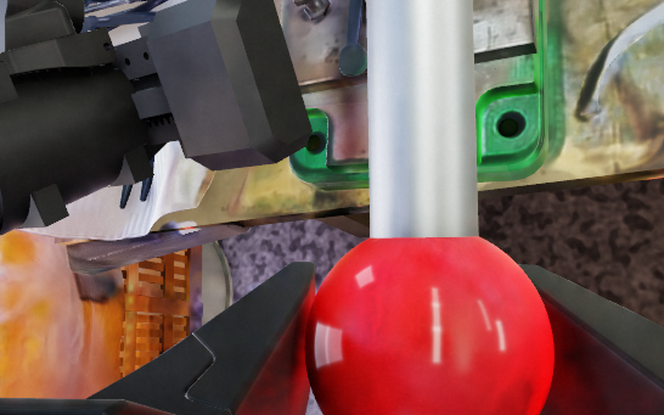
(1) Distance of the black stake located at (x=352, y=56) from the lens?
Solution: 358 millimetres
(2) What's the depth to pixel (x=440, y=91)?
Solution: 86 millimetres
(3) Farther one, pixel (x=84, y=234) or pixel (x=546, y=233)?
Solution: pixel (x=546, y=233)
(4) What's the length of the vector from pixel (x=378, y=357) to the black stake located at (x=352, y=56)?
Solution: 301 millimetres
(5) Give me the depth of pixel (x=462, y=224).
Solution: 86 millimetres
